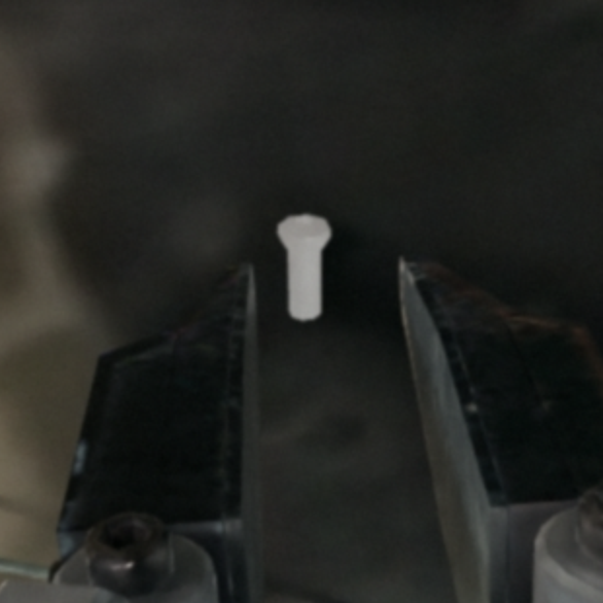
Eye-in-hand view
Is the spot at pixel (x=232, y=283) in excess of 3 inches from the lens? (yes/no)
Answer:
yes
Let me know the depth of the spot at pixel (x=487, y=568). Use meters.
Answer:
Maybe 0.084 meters.
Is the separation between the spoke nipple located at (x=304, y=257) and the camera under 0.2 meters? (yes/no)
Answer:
yes
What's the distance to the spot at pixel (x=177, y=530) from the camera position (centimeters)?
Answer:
Around 8.1 centimeters.
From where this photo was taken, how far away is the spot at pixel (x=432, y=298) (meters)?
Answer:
I'd say 0.116 meters.
